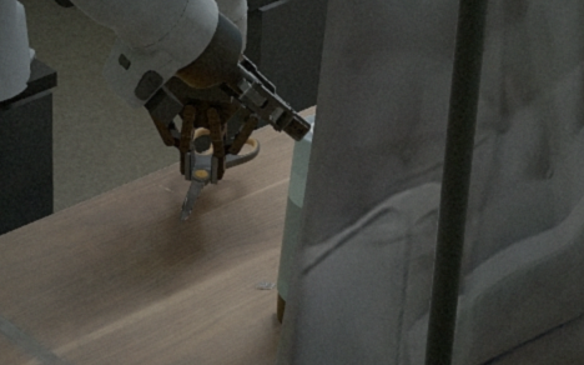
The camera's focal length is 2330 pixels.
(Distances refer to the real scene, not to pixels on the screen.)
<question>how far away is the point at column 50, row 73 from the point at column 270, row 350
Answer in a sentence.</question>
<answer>My estimate is 2.0 feet.</answer>
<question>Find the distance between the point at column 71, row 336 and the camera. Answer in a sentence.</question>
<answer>The depth is 8.1 feet.</answer>
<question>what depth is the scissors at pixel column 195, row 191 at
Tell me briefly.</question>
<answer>Roughly 8.7 feet from the viewpoint.</answer>
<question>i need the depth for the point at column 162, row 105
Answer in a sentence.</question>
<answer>The point at column 162, row 105 sits about 7.4 feet away.</answer>
